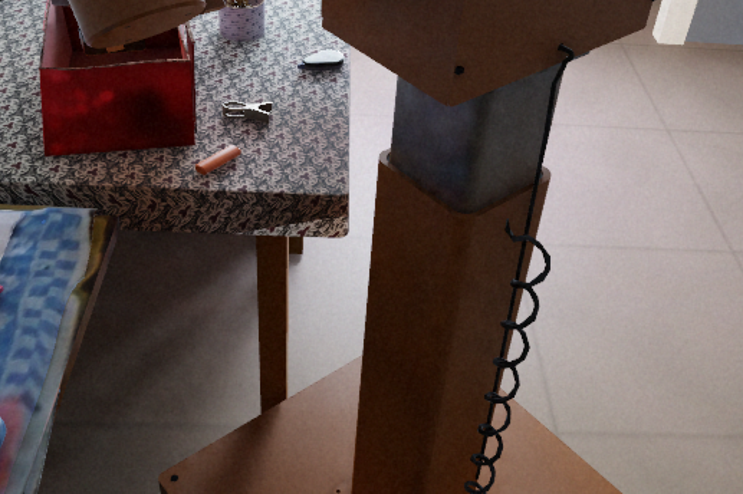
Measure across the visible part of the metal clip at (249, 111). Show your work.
True size ≈ 7.0 cm
Edges: (222, 110), (269, 112)
Apparent size = √((269 − 222)² + (112 − 110)²) = 47 px
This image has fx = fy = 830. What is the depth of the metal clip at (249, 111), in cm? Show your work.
Depth = focal length × true size / apparent size = 830 × 7.0 / 47 = 123.6 cm
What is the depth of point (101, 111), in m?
1.078
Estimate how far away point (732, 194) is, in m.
2.451
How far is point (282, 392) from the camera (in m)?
1.437
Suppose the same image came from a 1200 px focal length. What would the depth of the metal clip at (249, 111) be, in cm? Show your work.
Depth = focal length × true size / apparent size = 1200 × 7.0 / 47 = 178.7 cm
